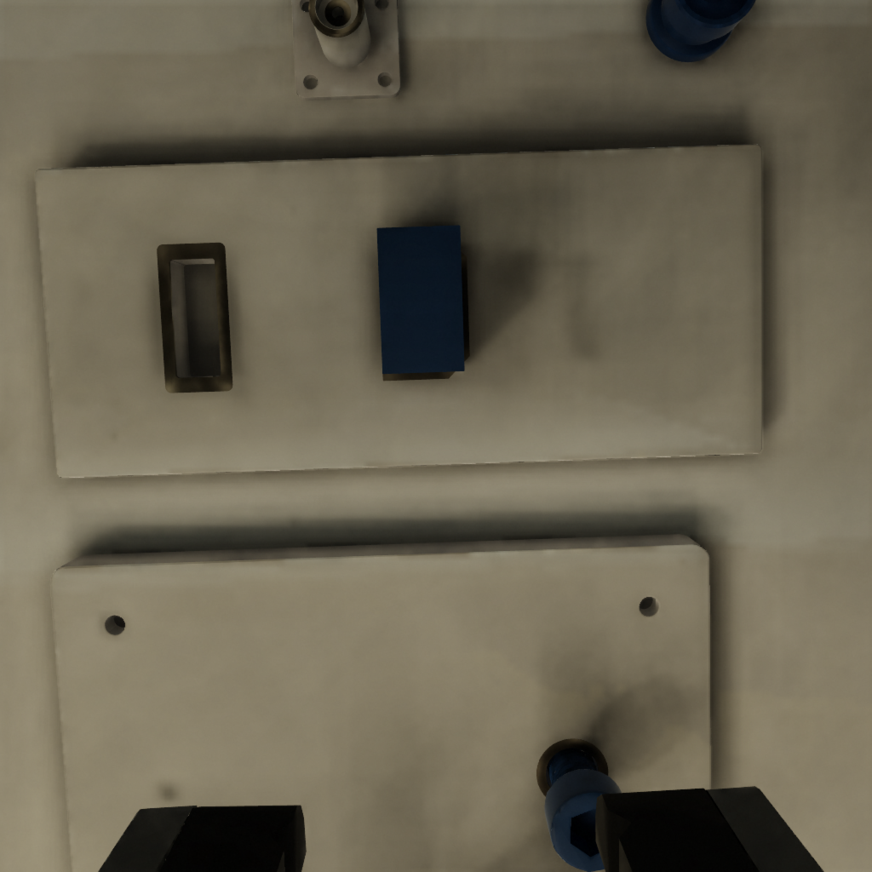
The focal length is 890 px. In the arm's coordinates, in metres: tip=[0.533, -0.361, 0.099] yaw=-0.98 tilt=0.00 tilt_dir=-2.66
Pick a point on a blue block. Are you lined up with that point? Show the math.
Blue block: pixel (411, 278)
Where the gripper would land: (443, 643)
Gap right in the image ~ -0.003 m
Gap up in the image ~ 0.060 m
Image right, in the arm's axes = (cos(yaw), sin(yaw)) = (cos(-0.98), sin(-0.98)) = (0.557, -0.830)
Image up, in the arm's axes = (-sin(yaw), cos(yaw)) = (0.830, 0.557)
Move = gap right * image right + gap up * image up = -0.003 * (0.557, -0.830) + 0.060 * (0.830, 0.557) = (0.048, 0.036) m
Target = tip + move = (0.533, -0.361) + (0.048, 0.036) = (0.581, -0.325) m
Length of the move = sqrt(0.048**2 + 0.036**2) = 0.060 m
Lined up (within 0.02 m)? 0.060 >= 0.02, so no
